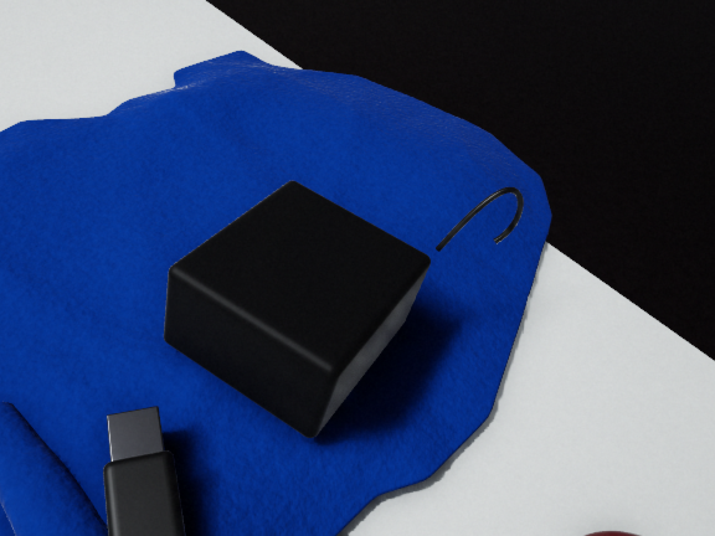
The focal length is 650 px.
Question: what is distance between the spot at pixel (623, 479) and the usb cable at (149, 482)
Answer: 0.14 meters

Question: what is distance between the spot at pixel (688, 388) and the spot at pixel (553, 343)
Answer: 0.05 meters

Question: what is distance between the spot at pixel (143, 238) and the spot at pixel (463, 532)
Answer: 0.14 meters

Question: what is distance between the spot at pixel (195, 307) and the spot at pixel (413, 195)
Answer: 0.12 meters

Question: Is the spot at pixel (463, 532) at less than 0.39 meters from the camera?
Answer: yes

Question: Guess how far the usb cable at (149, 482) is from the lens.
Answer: 0.14 meters

